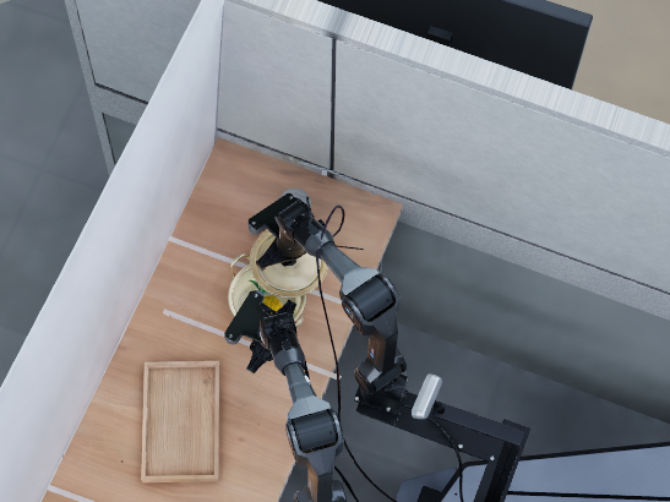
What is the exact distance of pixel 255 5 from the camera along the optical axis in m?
3.316

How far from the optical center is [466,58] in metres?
3.277

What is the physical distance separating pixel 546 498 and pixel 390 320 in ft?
3.097

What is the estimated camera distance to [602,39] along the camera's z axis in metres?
4.044

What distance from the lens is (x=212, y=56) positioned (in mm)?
3465

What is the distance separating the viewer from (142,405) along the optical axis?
11.988ft

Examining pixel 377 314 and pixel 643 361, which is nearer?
pixel 377 314

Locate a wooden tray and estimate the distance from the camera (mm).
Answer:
(167, 398), 3650 mm

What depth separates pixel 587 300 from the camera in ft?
12.951

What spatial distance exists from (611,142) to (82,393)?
3.883ft

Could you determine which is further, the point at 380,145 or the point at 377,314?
the point at 380,145

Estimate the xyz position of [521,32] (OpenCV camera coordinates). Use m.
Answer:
(0.386, -0.453, 3.603)

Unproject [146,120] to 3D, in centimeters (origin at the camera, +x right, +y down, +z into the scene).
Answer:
(-33.5, -23.2, 308.3)

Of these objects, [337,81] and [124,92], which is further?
[124,92]

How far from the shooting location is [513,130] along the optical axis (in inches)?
132.43

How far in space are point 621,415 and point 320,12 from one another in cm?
162.0

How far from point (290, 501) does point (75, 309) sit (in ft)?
4.426

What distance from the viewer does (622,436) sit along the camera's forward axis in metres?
4.418
